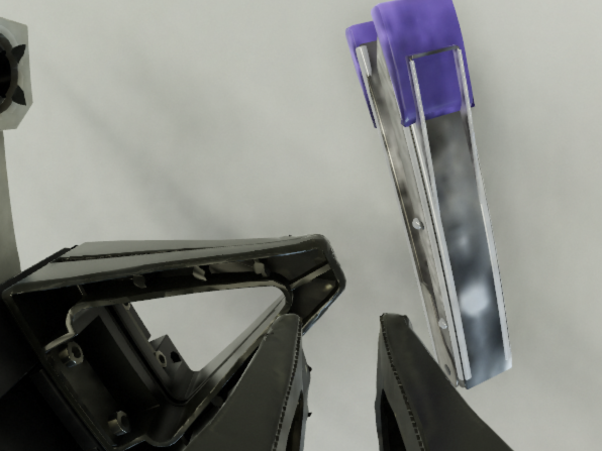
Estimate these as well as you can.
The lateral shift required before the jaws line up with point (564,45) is 64 mm to the right.
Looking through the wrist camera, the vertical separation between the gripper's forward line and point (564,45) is 45 mm up.
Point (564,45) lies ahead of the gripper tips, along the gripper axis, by 60 mm.
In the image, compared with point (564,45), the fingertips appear lower.
